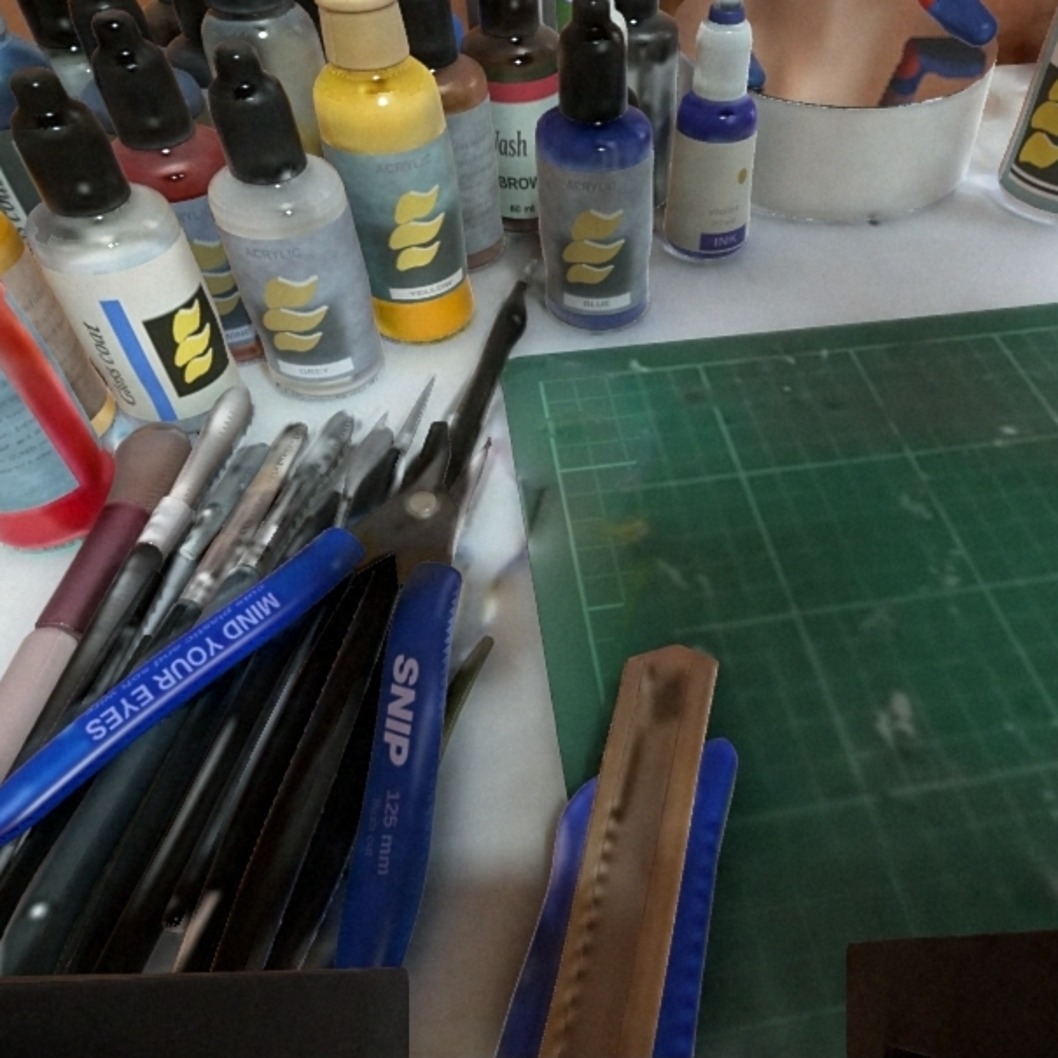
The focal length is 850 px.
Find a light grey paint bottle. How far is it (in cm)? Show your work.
Position in the image: (301, 291)
Opposite edges: (222, 239), (347, 195)
Apparent size = √((347 − 222)² + (239 − 195)²) = 133 px
True size ≈ 3.4 cm
Distance = focal length × true size ÷ apparent size = 850 × 3.4 ÷ 133 = 21.7 cm
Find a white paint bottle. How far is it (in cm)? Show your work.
Position in the image: (146, 280)
Opposite edges: (49, 283), (174, 215)
Apparent size = √((174 − 49)² + (283 − 215)²) = 142 px
True size ≈ 3.4 cm
Distance = focal length × true size ÷ apparent size = 850 × 3.4 ÷ 142 = 20.4 cm
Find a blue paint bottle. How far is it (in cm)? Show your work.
Position in the image: (593, 224)
Opposite edges: (594, 122), (594, 330)
Apparent size = 330 − 122 = 208 px
True size ≈ 5.9 cm
Distance = focal length × true size ÷ apparent size = 850 × 5.9 ÷ 208 = 24.1 cm
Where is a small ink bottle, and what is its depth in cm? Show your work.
Position in the image: (696, 184)
Opposite edges: (677, 116), (757, 125)
Apparent size = √((757 − 677)² + (125 − 116)²) = 81 px
True size ≈ 2.6 cm
Distance = focal length × true size ÷ apparent size = 850 × 2.6 ÷ 81 = 27.3 cm
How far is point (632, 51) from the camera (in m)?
0.281
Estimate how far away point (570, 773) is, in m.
0.183
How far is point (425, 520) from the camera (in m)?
0.209
